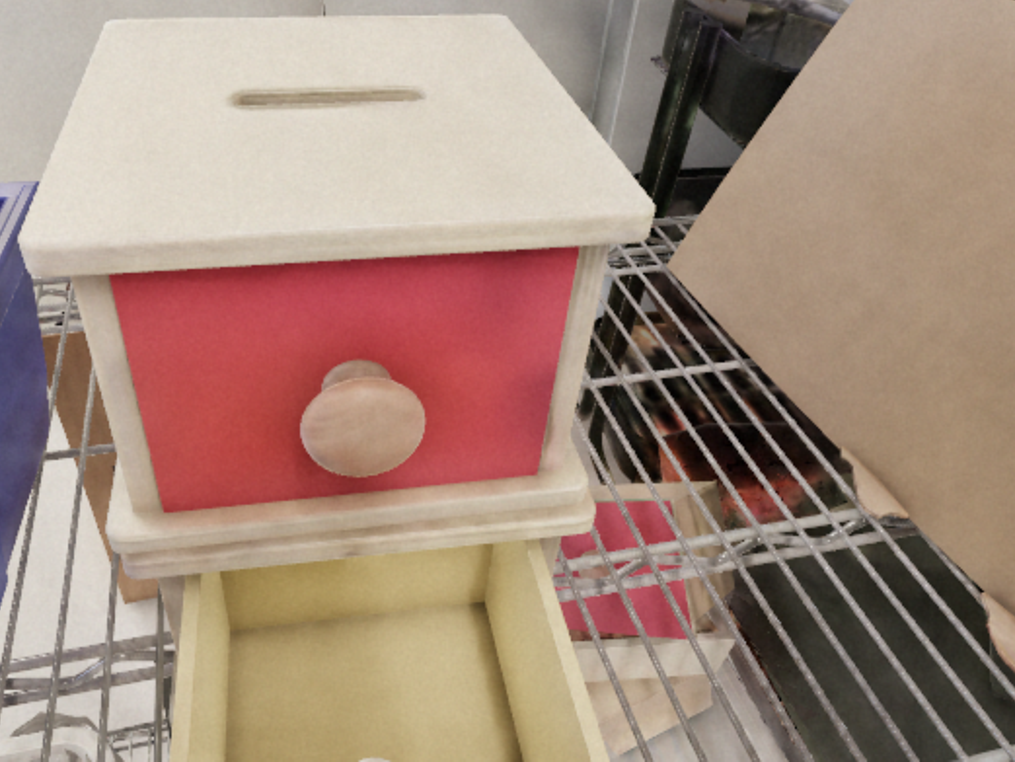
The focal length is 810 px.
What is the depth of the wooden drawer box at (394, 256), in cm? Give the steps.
Physical span ≈ 14.0 cm
Opposite edges: (74, 292), (650, 229)
Span in pixels = √((650 - 74)² + (292 - 229)²) = 579 px
Depth = focal length × physical span / span in pixels = 810 × 14.0 / 579 = 19.6 cm
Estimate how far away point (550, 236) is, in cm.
19.6
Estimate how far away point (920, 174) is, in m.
0.423
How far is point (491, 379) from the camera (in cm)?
23.0
